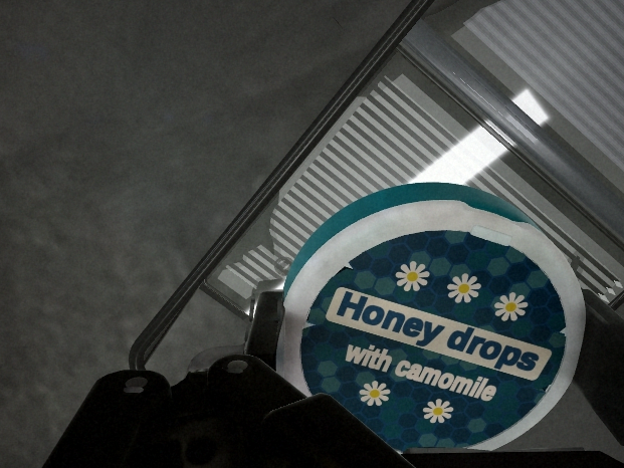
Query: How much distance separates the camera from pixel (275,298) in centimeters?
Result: About 15.2cm.
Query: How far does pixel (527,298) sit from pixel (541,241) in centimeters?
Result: About 1.5cm.
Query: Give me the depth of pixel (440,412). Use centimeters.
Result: About 15.8cm.
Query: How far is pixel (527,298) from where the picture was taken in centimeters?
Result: About 14.5cm.
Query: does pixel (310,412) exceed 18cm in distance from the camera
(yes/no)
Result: No.
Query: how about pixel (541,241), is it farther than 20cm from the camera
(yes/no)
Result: No.
